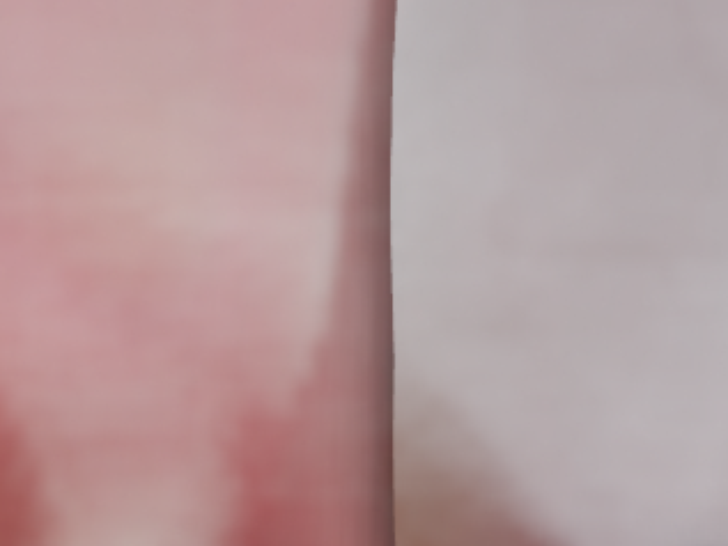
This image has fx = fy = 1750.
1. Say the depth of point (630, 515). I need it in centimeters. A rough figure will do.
13cm
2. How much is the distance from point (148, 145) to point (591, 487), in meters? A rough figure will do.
0.05m
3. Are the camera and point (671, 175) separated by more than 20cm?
no
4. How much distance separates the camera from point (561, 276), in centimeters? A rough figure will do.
14cm
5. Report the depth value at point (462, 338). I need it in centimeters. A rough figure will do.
14cm
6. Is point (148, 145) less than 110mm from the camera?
no
